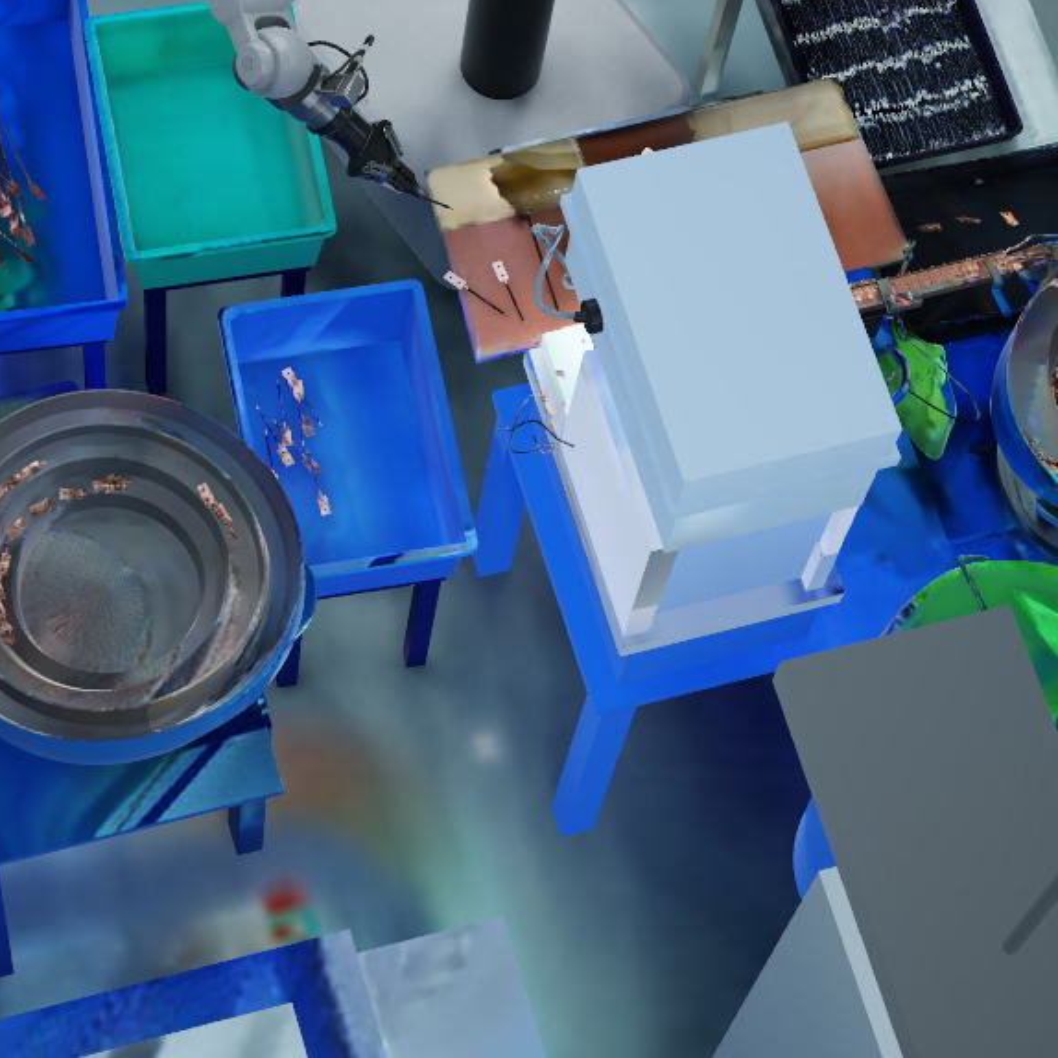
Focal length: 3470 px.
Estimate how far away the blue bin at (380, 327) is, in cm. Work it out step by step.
Actual span ≈ 43.7 cm
Edge pixels: (316, 293), (380, 587)
Span in pixels = √((380 − 316)² + (587 − 293)²) = 301 px
Distance = focal length × actual span ÷ span in pixels = 3470 × 43.7 ÷ 301 = 503.8 cm
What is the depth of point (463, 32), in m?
5.510
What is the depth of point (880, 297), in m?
4.688
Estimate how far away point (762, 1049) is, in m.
4.193
